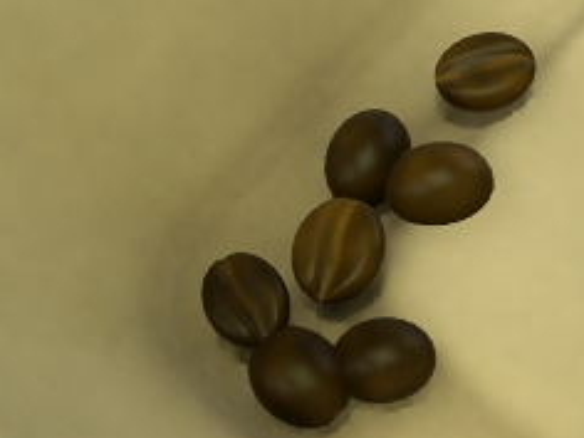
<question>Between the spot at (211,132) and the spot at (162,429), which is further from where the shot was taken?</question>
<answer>the spot at (211,132)</answer>
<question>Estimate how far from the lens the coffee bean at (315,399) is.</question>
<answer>0.103 m</answer>
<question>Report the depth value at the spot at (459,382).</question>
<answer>0.105 m</answer>
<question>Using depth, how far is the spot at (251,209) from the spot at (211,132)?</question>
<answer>0.010 m</answer>
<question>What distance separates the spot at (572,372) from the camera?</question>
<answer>0.103 m</answer>
